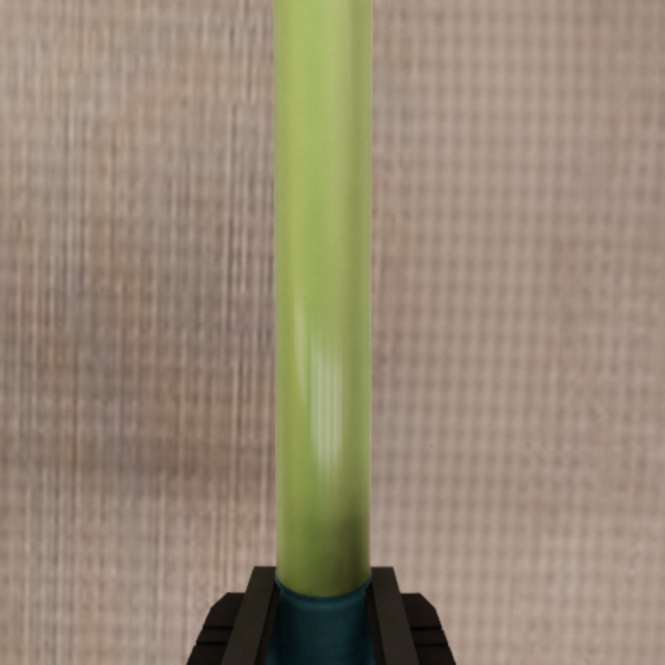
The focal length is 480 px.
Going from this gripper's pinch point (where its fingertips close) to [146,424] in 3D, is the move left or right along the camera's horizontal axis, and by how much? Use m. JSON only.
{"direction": "left", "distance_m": 0.088}

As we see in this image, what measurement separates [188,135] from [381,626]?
216 mm

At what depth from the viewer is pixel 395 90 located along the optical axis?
22.4cm

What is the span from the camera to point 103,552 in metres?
0.233

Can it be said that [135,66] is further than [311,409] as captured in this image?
Yes

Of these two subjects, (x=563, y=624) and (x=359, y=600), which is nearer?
(x=359, y=600)

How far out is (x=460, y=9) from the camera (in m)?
0.223

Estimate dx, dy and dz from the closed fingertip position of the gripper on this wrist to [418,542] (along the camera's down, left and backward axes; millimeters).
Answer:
(42, -44, -137)

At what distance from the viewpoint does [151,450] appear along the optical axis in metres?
0.231

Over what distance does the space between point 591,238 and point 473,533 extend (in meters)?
0.152

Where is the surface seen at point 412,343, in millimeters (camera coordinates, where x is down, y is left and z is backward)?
(5, -38, -229)

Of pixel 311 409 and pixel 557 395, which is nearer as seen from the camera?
pixel 311 409

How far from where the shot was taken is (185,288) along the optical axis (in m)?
0.228

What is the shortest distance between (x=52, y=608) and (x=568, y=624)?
252 mm

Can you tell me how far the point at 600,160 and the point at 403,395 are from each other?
0.145 m

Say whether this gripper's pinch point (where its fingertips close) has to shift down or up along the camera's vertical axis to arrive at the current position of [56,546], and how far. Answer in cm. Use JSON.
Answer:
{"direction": "down", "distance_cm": 4.4}

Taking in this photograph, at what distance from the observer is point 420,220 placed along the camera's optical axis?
227mm

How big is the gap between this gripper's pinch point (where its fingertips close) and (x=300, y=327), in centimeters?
6.2

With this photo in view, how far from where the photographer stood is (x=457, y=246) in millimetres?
227

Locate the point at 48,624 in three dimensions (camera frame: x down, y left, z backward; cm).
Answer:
(14.3, 13.9, -23.4)

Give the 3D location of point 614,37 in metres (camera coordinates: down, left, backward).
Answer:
(-0.138, -0.132, -0.223)

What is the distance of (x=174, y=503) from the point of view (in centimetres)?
23.2

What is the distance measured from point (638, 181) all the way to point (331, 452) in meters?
0.222

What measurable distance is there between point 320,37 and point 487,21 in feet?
0.604

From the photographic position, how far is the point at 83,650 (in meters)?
0.235
